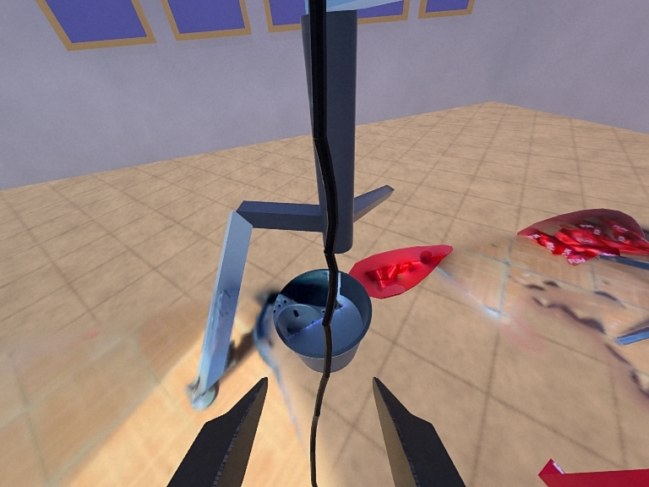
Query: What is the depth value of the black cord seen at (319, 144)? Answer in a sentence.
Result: The camera is separated from the black cord seen at (319, 144) by 9.3 centimetres.
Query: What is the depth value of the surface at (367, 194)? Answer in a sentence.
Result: The camera is separated from the surface at (367, 194) by 101.1 centimetres.
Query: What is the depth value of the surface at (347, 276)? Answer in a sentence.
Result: The camera is separated from the surface at (347, 276) by 76.3 centimetres.
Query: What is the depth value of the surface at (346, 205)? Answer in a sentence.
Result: The camera is separated from the surface at (346, 205) by 60.1 centimetres.
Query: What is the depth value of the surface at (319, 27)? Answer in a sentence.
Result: The camera is separated from the surface at (319, 27) by 7.4 centimetres.
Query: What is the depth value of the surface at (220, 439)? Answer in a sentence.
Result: The camera is separated from the surface at (220, 439) by 7.1 centimetres.
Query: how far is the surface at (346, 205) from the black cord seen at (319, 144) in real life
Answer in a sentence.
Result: A straight line from the black cord seen at (319, 144) to the surface at (346, 205) would be 51.5 centimetres long.
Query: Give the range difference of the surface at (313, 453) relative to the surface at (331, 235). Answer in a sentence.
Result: Behind the surface at (331, 235), at a greater camera distance, sits the surface at (313, 453), by 11.4 centimetres.
